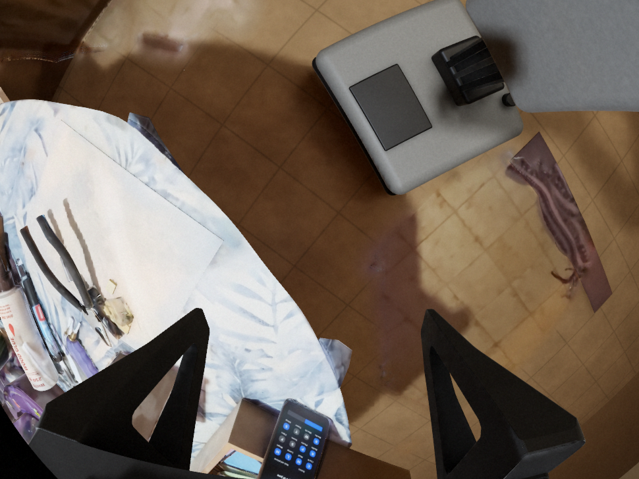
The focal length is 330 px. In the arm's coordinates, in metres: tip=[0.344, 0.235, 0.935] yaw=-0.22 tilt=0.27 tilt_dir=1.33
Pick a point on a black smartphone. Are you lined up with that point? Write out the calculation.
Black smartphone: pixel (290, 464)
Going straight down, the gripper lands at: (332, 161)
Error right in the picture ≈ -0.052 m
Error up in the picture ≈ -0.316 m
Picture right, in the arm's axes = (cos(yaw), sin(yaw)) = (cos(-0.22), sin(-0.22)) = (0.976, -0.218)
Picture up, in the arm's axes = (-sin(yaw), cos(yaw)) = (0.218, 0.976)
Move = error right · picture right + error up · picture up = -0.052 · (0.976, -0.218) + (-0.316) · (0.218, 0.976) = (-0.120, -0.297) m
Goal = tip + move = (0.344, 0.235) + (-0.120, -0.297) = (0.224, -0.062) m
Distance to move = √((-0.120)² + (-0.297)²) = 0.320 m
Lined up (within 0.02 m)? 0.320 ≥ 0.02, so no
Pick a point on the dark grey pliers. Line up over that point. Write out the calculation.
Dark grey pliers: pixel (29, 241)
Going straight down, the gripper lands at: (332, 161)
Error right in the picture ≈ -0.379 m
Error up in the picture ≈ -0.008 m
Picture right, in the arm's axes = (cos(yaw), sin(yaw)) = (cos(-0.22), sin(-0.22)) = (0.976, -0.218)
Picture up, in the arm's axes = (-sin(yaw), cos(yaw)) = (0.218, 0.976)
Move = error right · picture right + error up · picture up = -0.379 · (0.976, -0.218) + (-0.008) · (0.218, 0.976) = (-0.372, 0.075) m
Goal = tip + move = (0.344, 0.235) + (-0.372, 0.075) = (-0.028, 0.310) m
Distance to move = √((-0.372)² + 0.075²) = 0.379 m
Lined up already (within 0.02 m)? 0.379 ≥ 0.02, so no
